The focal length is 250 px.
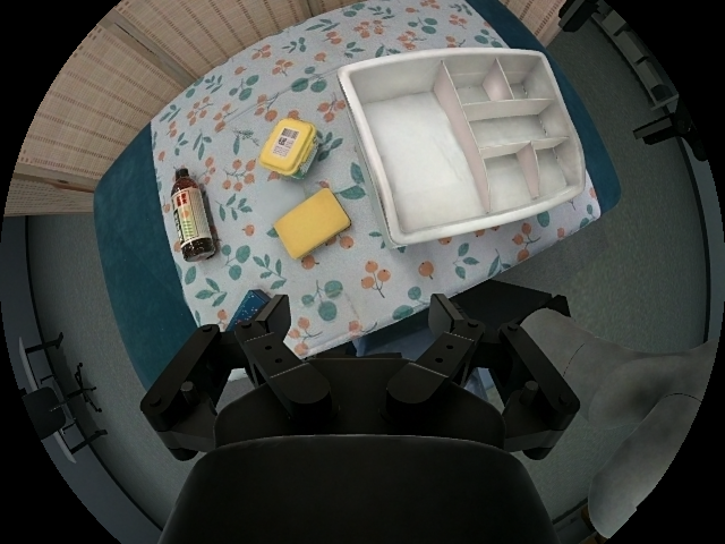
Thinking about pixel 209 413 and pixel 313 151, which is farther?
pixel 313 151

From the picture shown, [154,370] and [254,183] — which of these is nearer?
[254,183]

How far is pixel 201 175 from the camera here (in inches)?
16.69

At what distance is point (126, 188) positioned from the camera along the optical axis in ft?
1.459

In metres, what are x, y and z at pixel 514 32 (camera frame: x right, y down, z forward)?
(0.396, -0.622, 0.345)

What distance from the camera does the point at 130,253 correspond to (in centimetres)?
45.4

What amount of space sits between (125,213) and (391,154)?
0.714m

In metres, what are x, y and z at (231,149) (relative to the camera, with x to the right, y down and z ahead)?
(-0.264, -0.248, 0.416)

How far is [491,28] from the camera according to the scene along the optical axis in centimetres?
35.0

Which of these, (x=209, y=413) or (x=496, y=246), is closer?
(x=209, y=413)

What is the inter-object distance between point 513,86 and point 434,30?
38.6 cm

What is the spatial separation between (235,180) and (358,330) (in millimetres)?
366

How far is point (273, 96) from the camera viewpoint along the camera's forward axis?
402 mm

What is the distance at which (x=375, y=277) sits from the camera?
1.355 feet

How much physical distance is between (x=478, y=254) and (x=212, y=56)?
0.990m

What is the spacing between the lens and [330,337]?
1.396ft

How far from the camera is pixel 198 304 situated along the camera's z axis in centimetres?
44.2
